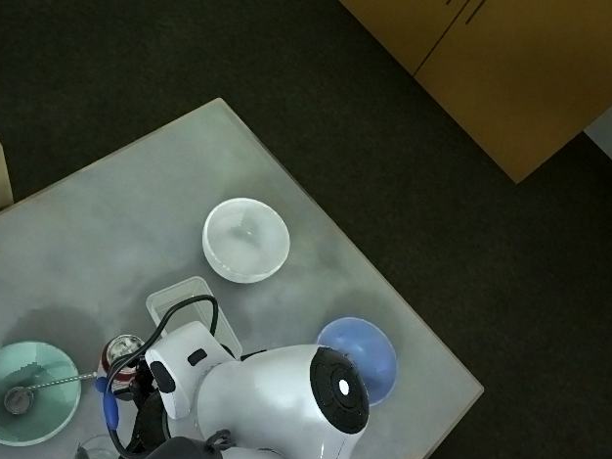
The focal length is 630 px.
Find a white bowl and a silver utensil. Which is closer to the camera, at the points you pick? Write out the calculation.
White bowl: at (262, 244), depth ≈ 113.4 cm
Silver utensil: at (12, 400), depth ≈ 88.4 cm
Comparison: 88.4 < 113.4
Closer to the camera: silver utensil
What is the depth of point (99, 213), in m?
1.07
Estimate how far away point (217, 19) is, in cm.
240.3
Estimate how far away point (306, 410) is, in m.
0.47
